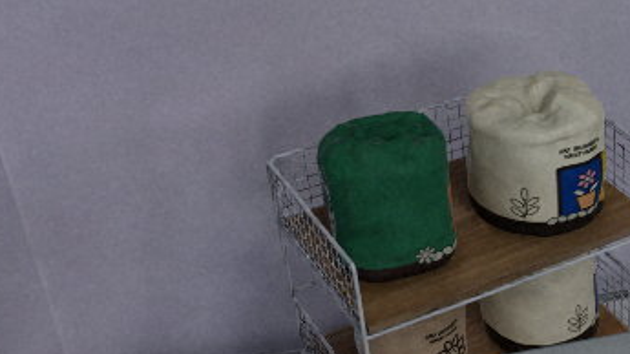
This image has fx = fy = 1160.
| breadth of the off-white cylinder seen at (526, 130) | 12 centimetres |
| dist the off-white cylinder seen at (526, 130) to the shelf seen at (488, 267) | 13 centimetres |
